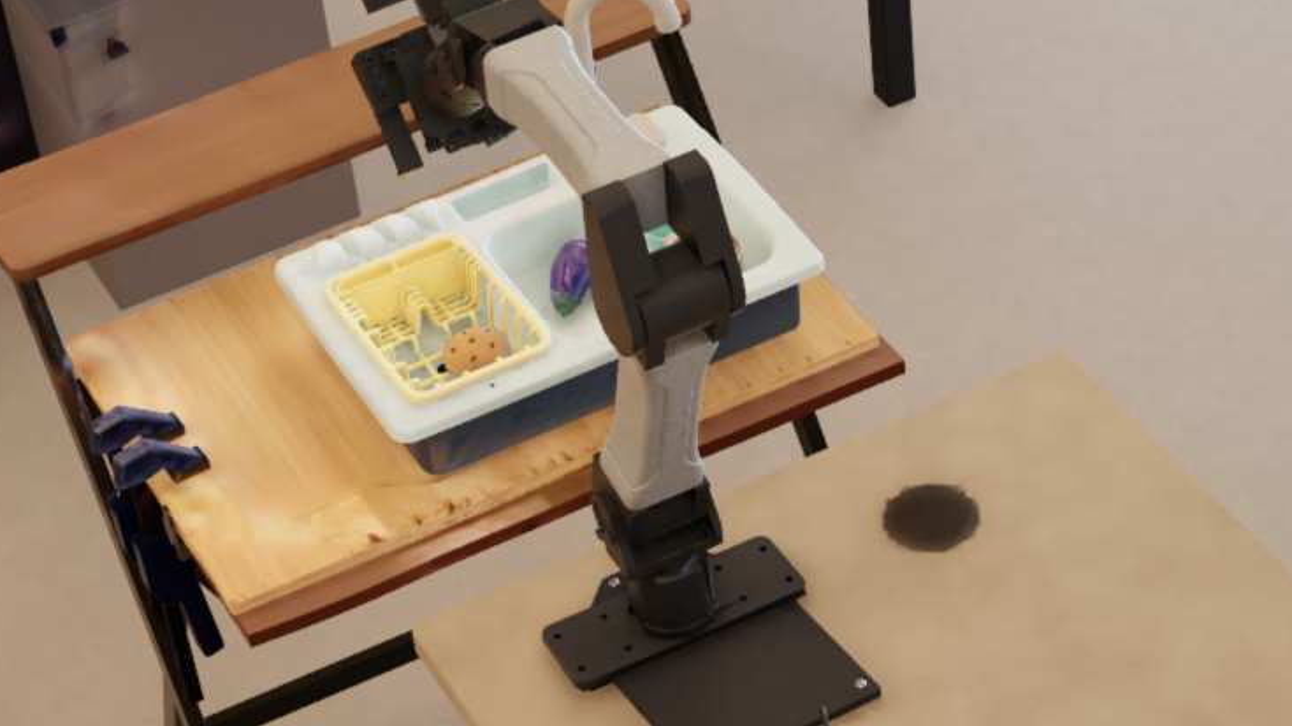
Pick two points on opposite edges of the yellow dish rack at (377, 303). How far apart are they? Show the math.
Physical size: about 13.2 cm
Opposite edges: (364, 346), (507, 285)
Apparent size = sqrt((507 - 364)^2 + (346 - 285)^2) = 155 px
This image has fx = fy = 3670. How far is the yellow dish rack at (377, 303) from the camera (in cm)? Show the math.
Distance from the camera = focal length * physical size / apparent size = 3670 * 13.2 / 155 = 312.5 cm
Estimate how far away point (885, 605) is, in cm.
282.1
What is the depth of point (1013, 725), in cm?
270.5
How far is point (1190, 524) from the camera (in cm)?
283.5
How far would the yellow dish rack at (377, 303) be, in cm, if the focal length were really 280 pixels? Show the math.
Distance from the camera = focal length * physical size / apparent size = 280 * 13.2 / 155 = 23.8 cm
